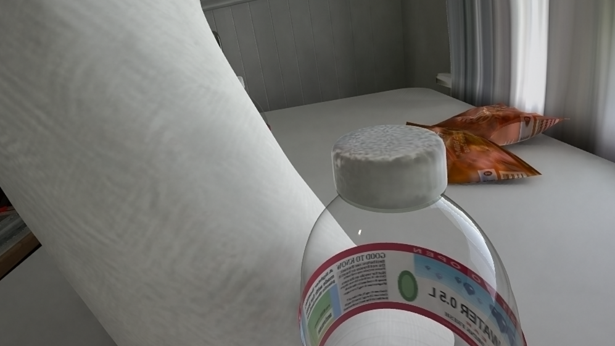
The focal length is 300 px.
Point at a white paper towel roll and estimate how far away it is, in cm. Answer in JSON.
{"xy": [181, 291], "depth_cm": 14.0}
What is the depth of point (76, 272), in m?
0.159
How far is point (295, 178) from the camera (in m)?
0.170
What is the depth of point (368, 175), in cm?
6.8
